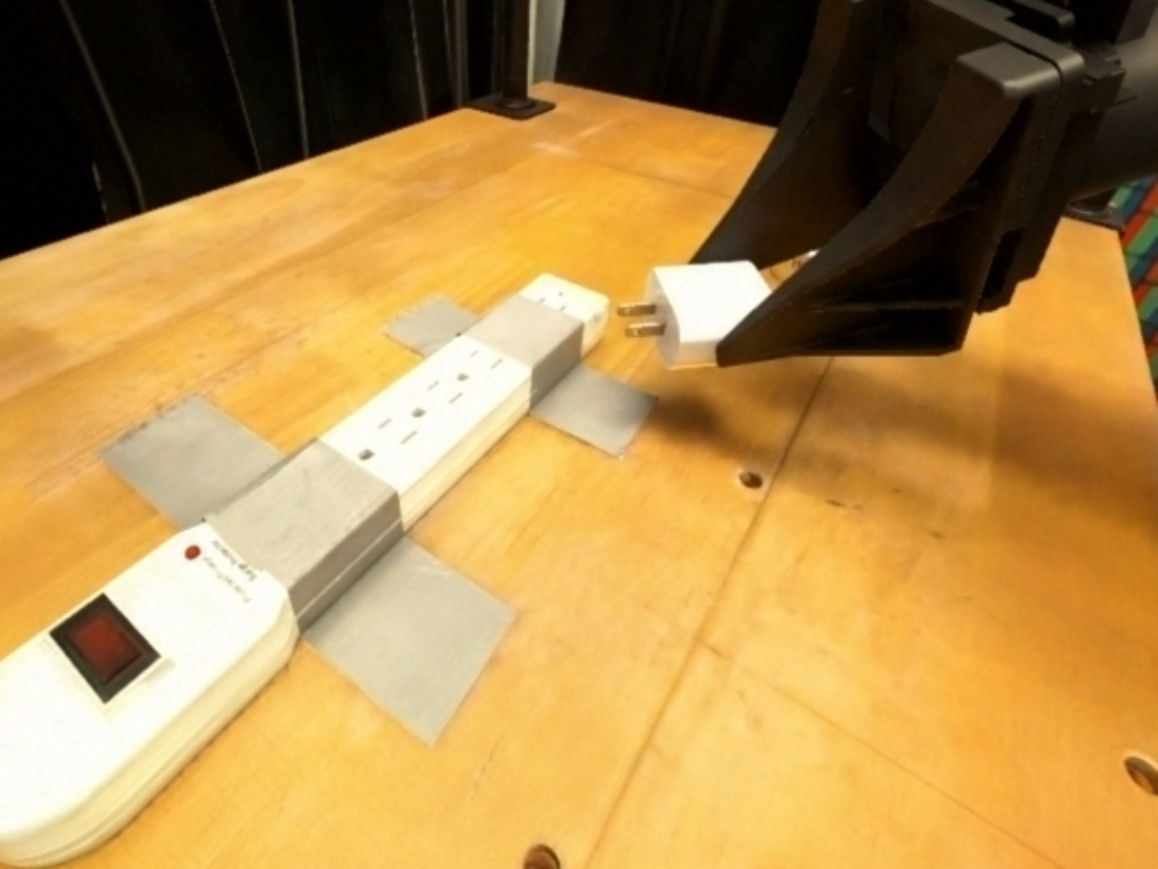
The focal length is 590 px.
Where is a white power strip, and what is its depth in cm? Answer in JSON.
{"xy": [4, 789], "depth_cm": 13.6}
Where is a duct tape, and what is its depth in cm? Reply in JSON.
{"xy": [591, 393], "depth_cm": 29.3}
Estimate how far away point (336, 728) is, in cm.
17.3
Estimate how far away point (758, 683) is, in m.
0.187
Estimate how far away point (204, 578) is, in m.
0.180
